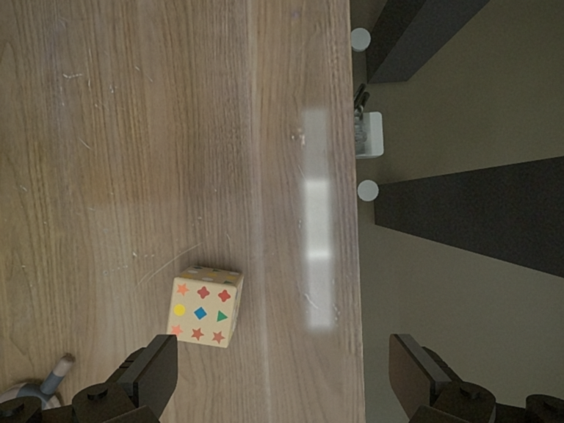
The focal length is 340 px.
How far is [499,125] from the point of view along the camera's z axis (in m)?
1.210

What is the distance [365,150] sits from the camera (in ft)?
2.823

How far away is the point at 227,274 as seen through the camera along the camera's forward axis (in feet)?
1.135

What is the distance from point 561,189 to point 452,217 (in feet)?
0.868

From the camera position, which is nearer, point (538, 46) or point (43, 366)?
point (43, 366)

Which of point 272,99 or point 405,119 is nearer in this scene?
point 272,99

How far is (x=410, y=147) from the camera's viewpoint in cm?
121.6

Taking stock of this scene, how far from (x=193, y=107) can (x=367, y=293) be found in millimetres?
1049

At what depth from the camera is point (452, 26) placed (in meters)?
0.821

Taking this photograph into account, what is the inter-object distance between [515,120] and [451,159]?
26.4 cm

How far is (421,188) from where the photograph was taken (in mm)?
785

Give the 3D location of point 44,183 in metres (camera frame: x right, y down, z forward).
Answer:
(-0.252, -0.030, 0.362)

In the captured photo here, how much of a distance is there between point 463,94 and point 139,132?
120.7cm

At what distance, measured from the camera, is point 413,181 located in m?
0.836

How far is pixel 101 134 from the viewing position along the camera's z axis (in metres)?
0.359

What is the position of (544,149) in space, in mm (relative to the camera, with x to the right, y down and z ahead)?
(934, -221, 1211)
